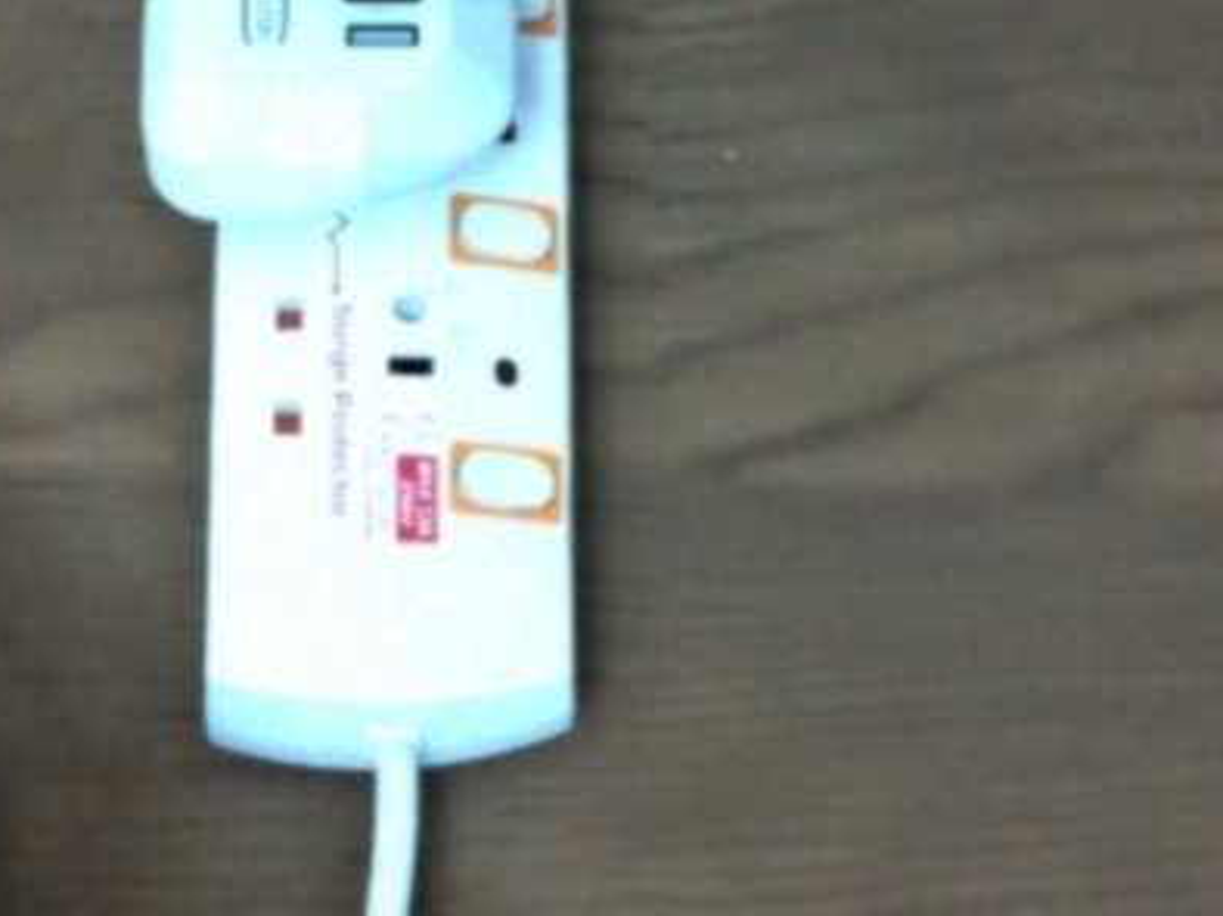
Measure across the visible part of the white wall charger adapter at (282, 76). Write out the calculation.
Physical span: about 6.8 cm
Endpoints: (143, 76), (515, 76)
Apparent span = 515 - 143 = 372 px
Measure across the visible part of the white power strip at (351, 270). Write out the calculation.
Physical span: about 6.5 cm
Endpoints: (218, 270), (571, 270)
Apparent span = 571 - 218 = 353 px
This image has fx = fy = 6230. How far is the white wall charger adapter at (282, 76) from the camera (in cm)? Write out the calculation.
Depth = focal length * physical span / apparent span = 6230 * 6.8 / 372 = 113.9 cm
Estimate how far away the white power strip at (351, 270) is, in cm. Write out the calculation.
Depth = focal length * physical span / apparent span = 6230 * 6.5 / 353 = 114.7 cm
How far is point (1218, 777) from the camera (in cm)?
111.6
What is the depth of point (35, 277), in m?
1.17
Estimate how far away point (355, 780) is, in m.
1.11
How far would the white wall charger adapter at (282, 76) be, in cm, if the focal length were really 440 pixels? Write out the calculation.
Depth = focal length * physical span / apparent span = 440 * 6.8 / 372 = 8.0 cm
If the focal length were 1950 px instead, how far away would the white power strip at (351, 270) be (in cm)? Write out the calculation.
Depth = focal length * physical span / apparent span = 1950 * 6.5 / 353 = 35.9 cm
